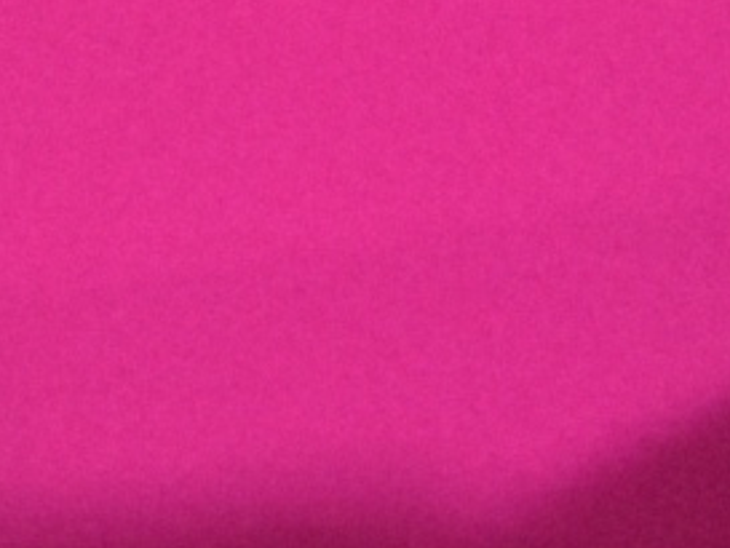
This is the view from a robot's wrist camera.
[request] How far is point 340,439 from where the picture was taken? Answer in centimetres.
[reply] 8.5 cm.
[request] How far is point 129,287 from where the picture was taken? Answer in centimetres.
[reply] 8.5 cm.
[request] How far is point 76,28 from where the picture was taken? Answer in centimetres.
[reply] 8.6 cm.
